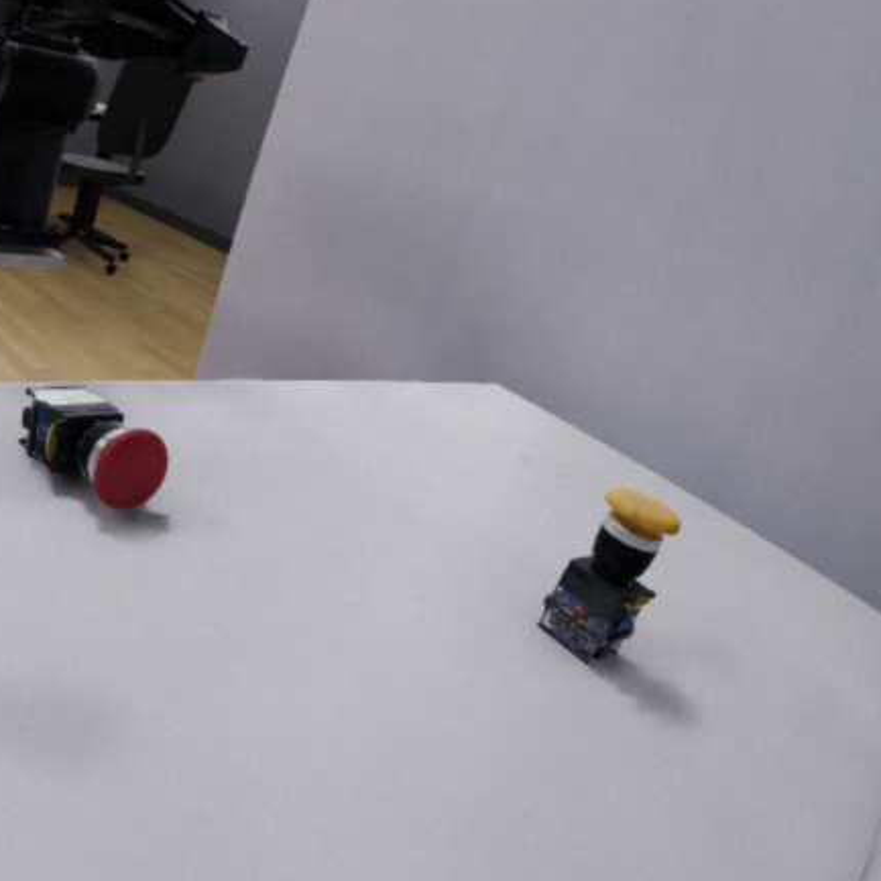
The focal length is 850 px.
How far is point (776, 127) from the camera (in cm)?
60.6
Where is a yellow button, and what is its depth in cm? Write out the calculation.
Location: (576, 619)
Edges: (569, 650), (656, 498)
Apparent size = √((656 − 569)² + (650 − 498)²) = 175 px
Physical size ≈ 8.1 cm
Distance from the camera = focal length × physical size ÷ apparent size = 850 × 8.1 ÷ 175 = 39.3 cm
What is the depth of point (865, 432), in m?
0.59
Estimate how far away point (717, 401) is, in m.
0.68
